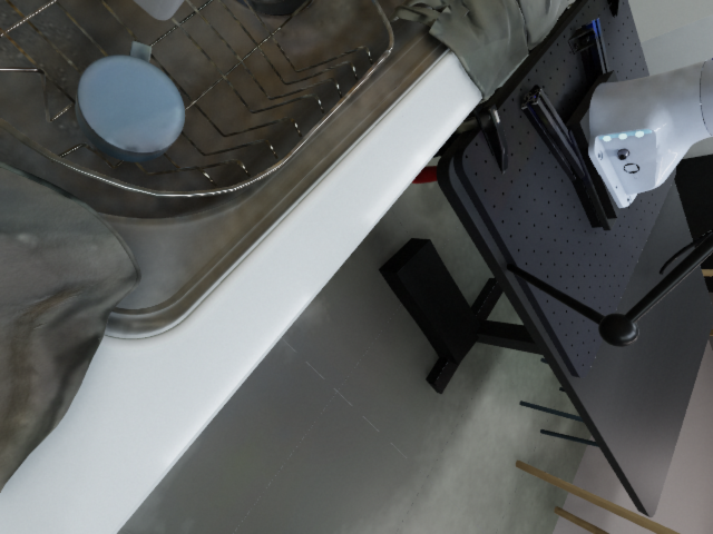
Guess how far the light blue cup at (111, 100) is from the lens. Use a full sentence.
The camera sees the light blue cup at (111, 100) at a depth of 29.5 cm.
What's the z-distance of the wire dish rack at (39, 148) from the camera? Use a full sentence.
From the viewpoint of this photo, the wire dish rack at (39, 148) is 21.1 cm away.
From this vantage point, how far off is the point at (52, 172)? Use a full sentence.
The distance from the camera to the point at (52, 172) is 35.0 cm.
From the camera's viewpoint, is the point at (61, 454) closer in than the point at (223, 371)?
Yep
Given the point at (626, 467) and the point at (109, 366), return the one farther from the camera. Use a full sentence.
Measured from the camera, the farther of the point at (626, 467) and the point at (109, 366) is the point at (626, 467).
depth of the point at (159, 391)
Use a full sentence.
Along the camera's viewing axis, the point at (159, 391) is 23.0 cm out.
